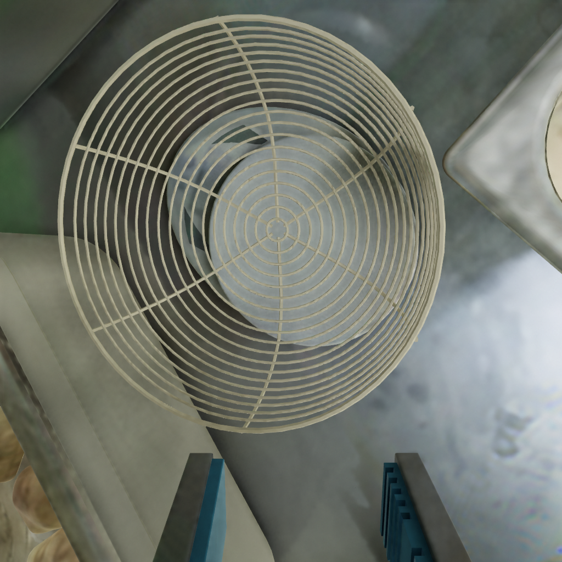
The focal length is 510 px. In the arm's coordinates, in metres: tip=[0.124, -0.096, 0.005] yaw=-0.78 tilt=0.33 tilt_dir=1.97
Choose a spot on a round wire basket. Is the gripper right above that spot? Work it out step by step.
Round wire basket: at (436, 267)
Where the gripper would land: (350, 401)
Offset right in the picture ≈ 0.029 m
Offset up in the picture ≈ 0.051 m
Picture right, in the arm's axes = (cos(yaw), sin(yaw)) = (cos(-0.78), sin(-0.78)) = (0.711, -0.703)
Picture up, in the arm's axes = (-sin(yaw), cos(yaw)) = (0.703, 0.711)
Move = offset right × picture right + offset up × picture up = 0.029 × (0.711, -0.703) + 0.051 × (0.703, 0.711) = (0.056, 0.016) m
New position = tip + move = (0.124, -0.096) + (0.056, 0.016) = (0.180, -0.080) m
Distance to move = √(0.056² + 0.016²) = 0.058 m
Lined up (within 0.02 m)? 0.058 ≥ 0.02, so no
